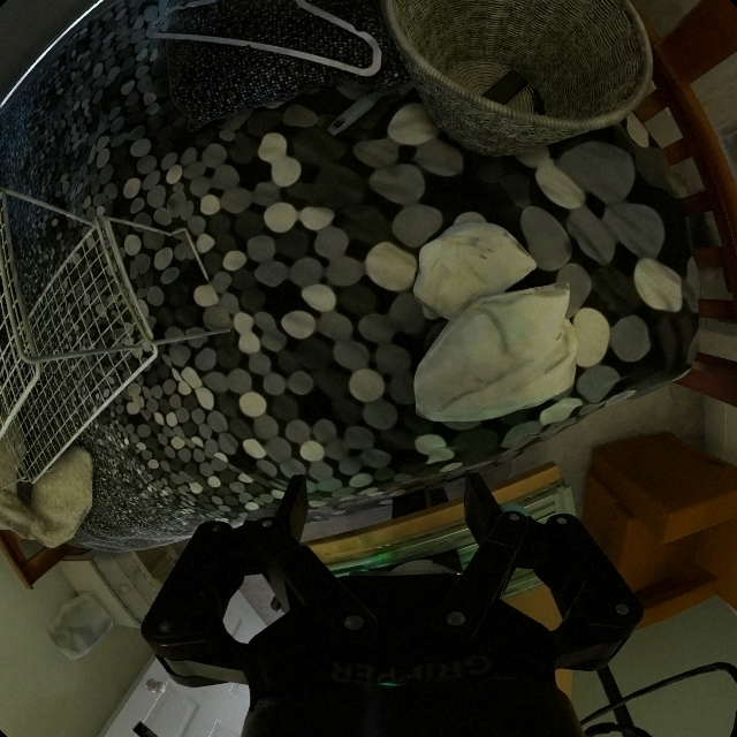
lateral/vertical alignment correction for the wicker basket near 449,100 right by 3 in, then up by 11 in
How much do the fingers need to go left or right to get in line with the wire shelf near 59,356? left by 12 in
Distance the end effector must still advance to come level with the wicker basket near 449,100? 6 in
What's the hand-relative offset to pixel 389,204? right by 1 in, then up by 9 in, then forward by 15 in
How much reach is still needed along the approach axis to get level with the wire shelf near 59,356? 3 in
how much do we translate the arm in the plane at right angles to the fingers to target pixel 527,131 right by 6 in, then up by 10 in
